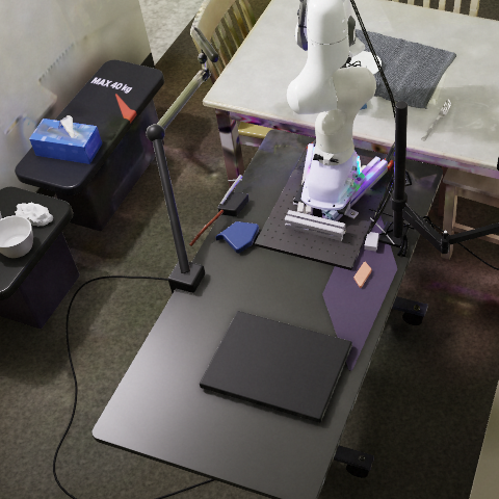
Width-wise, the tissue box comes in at seventeen centimetres.
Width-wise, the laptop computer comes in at thirty-four centimetres.
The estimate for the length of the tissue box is twenty-five centimetres.
